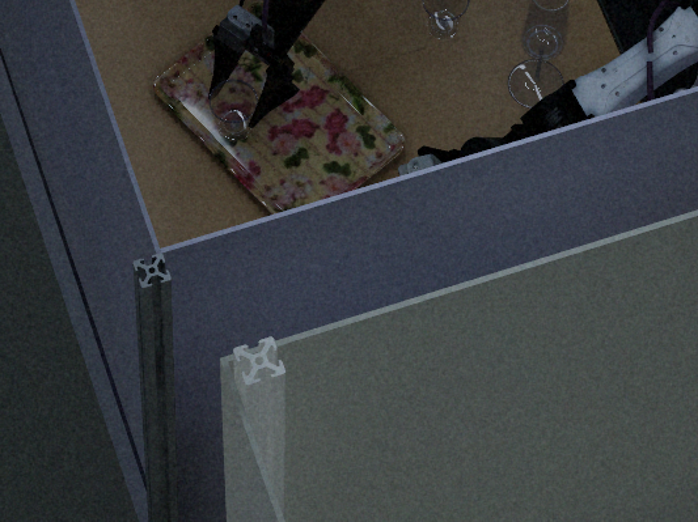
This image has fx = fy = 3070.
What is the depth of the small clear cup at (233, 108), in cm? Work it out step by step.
True size ≈ 8.3 cm
Edges: (233, 79), (233, 141)
Size in the image = 141 - 79 = 62 px
Distance from the camera = focal length * true size / size in the image = 3070 * 8.3 / 62 = 411.0 cm
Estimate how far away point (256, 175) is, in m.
4.026
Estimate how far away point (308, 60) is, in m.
4.100
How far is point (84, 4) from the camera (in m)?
4.125
